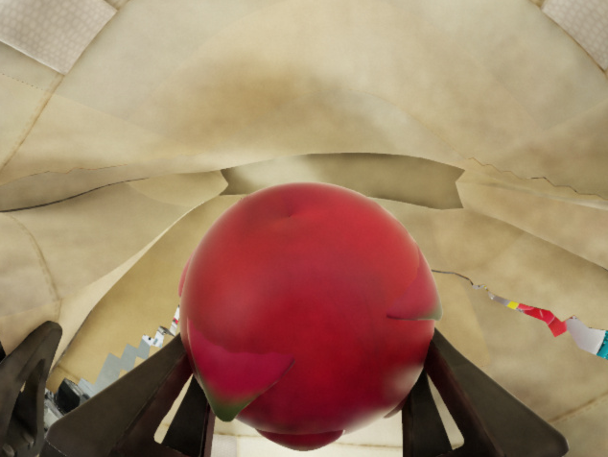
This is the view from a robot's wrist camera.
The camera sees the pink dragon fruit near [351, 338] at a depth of 0.05 metres.
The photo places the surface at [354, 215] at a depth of 0.07 metres.
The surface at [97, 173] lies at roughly 0.11 metres from the camera.
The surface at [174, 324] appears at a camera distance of 0.35 metres.
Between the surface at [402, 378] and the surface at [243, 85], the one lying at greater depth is the surface at [243, 85].
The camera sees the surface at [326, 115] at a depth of 0.20 metres.
